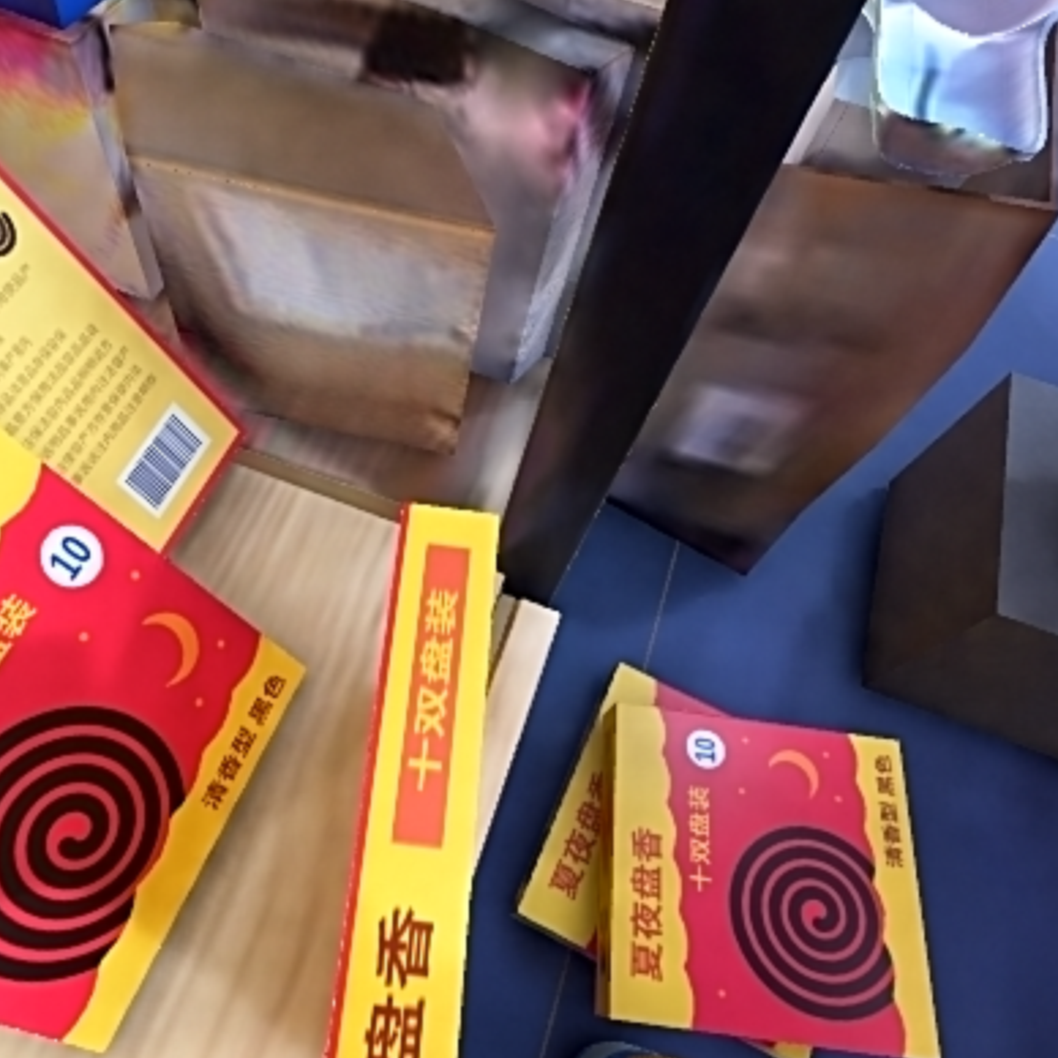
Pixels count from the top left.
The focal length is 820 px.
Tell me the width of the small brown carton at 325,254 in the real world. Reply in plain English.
I'd estimate 11.5 cm.

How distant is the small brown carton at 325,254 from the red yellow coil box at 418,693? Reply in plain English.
Close to 16.5 cm.

